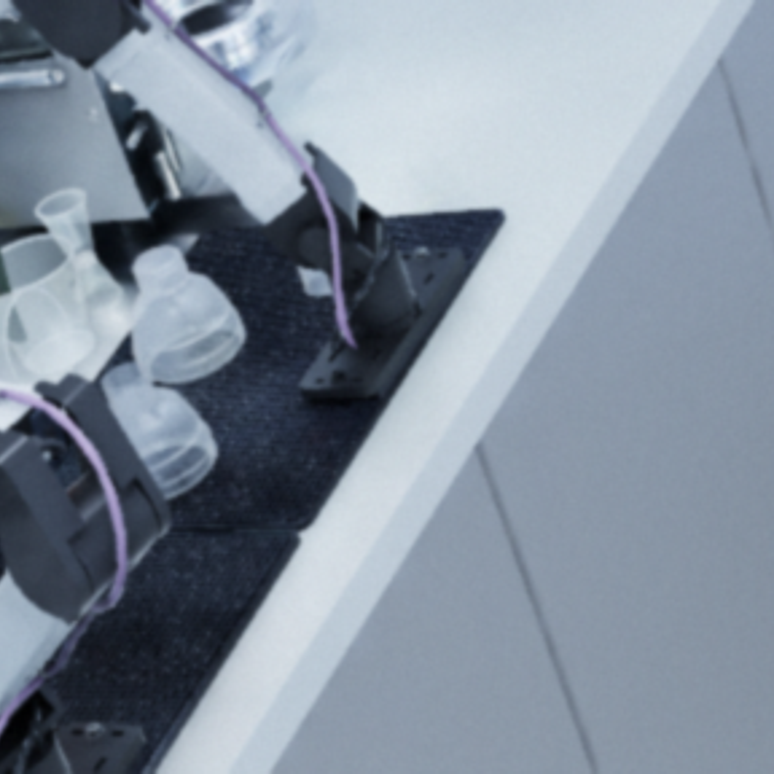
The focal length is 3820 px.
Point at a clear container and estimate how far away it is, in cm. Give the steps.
Location: (165, 337)
Edges: (139, 290), (217, 367)
Size in the image = sqrt((217 - 139)**2 + (367 - 290)**2) = 110 px
Real size ~ 9.1 cm
Distance = focal length * real size / size in the image = 3820 * 9.1 / 110 = 316.0 cm
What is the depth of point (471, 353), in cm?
305.9
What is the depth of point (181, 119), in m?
2.99
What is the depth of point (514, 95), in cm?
341.6
